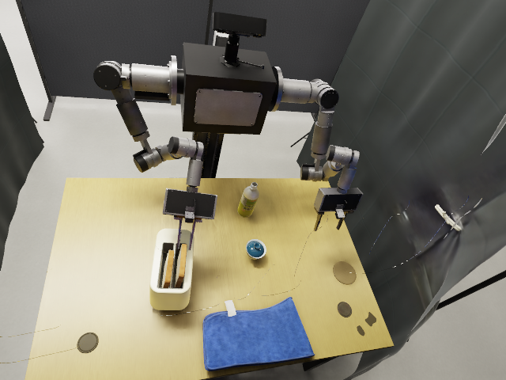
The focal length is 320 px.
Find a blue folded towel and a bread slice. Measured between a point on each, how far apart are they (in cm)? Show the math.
Blue folded towel: at (243, 339), depth ≈ 105.4 cm
Bread slice: at (182, 267), depth ≈ 98.1 cm
Gap in the image plane ≈ 31.4 cm
Depth gap = 105.4 - 98.1 = 7.3 cm
Distance = √(gap in the image plane² + depth gap²) = √(31.4² + 7.3²) = 32.2 cm
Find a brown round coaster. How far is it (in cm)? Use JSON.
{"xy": [347, 275], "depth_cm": 131.8}
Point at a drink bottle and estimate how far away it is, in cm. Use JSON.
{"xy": [243, 209], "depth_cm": 133.7}
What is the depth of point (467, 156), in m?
1.278
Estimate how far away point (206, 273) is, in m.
1.195
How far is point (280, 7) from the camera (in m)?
2.258
